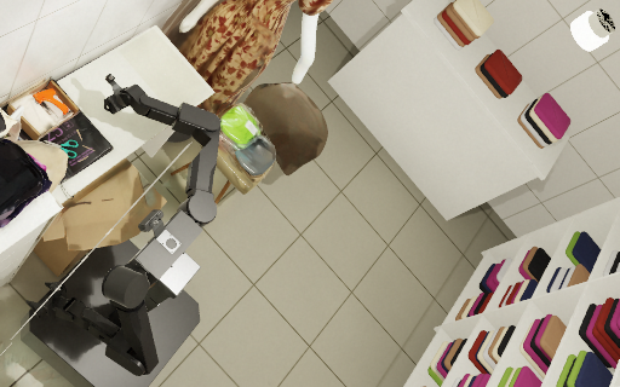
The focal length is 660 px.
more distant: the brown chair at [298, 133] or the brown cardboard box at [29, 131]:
brown chair
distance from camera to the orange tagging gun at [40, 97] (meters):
2.5
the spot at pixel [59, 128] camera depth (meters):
2.6
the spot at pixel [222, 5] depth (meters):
2.9
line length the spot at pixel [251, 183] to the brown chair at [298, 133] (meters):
0.4
